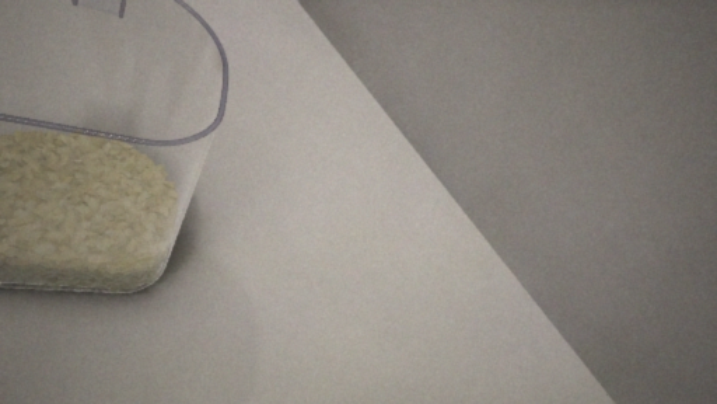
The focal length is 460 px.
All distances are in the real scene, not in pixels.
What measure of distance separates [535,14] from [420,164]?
0.092 m

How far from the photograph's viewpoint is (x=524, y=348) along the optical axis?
0.207 metres

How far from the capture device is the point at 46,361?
0.129 meters

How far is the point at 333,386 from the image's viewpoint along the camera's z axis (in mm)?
159

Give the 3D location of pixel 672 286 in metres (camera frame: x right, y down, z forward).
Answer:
(0.129, 0.035, 0.190)

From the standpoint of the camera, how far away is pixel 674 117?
17.6 cm

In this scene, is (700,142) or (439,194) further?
(439,194)

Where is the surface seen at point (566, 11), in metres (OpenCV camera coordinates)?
(0.087, -0.080, 0.195)

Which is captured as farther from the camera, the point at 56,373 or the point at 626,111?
the point at 626,111

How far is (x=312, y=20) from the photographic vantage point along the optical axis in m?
0.313

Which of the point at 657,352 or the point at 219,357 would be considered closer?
the point at 219,357

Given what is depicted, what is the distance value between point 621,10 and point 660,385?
15.9 cm

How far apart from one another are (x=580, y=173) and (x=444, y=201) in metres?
0.068

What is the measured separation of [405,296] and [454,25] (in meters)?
0.138

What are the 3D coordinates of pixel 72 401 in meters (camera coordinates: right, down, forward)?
(-0.077, 0.054, 0.126)

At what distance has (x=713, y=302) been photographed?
181 mm

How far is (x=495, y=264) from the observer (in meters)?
0.233

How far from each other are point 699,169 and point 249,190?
0.175 meters

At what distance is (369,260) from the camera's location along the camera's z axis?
0.656 feet

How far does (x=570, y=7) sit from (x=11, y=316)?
227 mm

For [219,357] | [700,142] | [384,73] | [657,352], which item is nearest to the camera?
[219,357]

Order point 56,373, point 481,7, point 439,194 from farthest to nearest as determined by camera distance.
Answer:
point 439,194, point 481,7, point 56,373

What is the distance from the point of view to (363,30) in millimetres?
281
